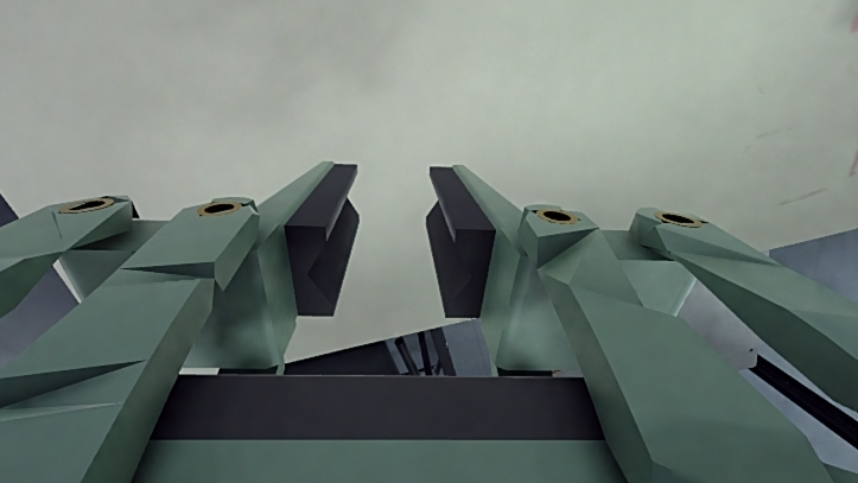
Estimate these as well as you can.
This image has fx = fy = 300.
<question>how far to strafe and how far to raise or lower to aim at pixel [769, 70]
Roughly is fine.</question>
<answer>Right by 20 cm; up by 4 cm.</answer>
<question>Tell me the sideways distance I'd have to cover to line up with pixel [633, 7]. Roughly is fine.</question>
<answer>Right by 12 cm.</answer>
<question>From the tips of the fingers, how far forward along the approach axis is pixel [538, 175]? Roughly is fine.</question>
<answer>Roughly 8 cm.</answer>
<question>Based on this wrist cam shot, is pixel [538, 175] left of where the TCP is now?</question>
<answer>No.</answer>
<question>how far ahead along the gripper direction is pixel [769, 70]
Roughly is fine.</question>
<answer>Roughly 8 cm.</answer>
